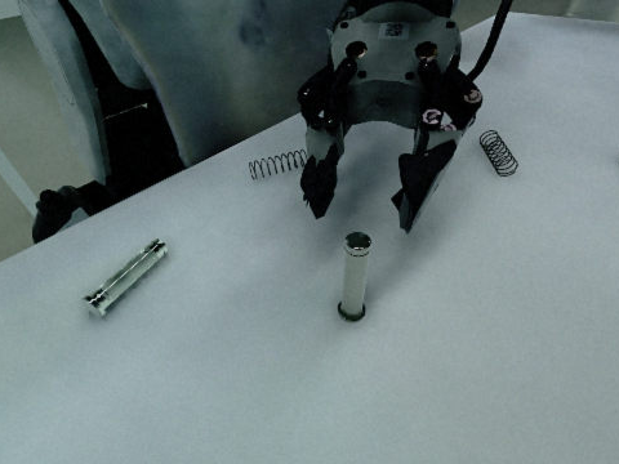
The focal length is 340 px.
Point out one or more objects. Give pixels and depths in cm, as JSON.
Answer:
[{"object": "silver metal pin", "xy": [355, 246], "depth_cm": 15.2}]

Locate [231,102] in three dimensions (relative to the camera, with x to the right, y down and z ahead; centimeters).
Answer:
(-8.4, -13.9, 35.9)

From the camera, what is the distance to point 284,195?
0.28 meters

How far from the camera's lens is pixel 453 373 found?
0.17m

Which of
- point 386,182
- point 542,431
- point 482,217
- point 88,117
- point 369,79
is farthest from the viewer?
point 88,117

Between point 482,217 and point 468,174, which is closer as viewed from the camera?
point 482,217

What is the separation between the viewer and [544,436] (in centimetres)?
14.9

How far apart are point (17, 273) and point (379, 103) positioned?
0.27 m

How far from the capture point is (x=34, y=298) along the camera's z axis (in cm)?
20.8

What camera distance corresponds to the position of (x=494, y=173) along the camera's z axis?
289 mm

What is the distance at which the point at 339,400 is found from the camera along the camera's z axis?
0.528 ft

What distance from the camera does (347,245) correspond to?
15.4 centimetres

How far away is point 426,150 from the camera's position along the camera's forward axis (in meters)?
0.16

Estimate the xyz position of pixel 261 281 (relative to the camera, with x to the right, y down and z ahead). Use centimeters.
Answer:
(-3.1, 3.1, 21.3)

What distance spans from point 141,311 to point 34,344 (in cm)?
5.9

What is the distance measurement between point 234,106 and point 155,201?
14.8 cm

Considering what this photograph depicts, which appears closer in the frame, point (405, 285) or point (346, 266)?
point (346, 266)

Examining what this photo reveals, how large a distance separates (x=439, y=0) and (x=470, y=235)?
14.7 cm
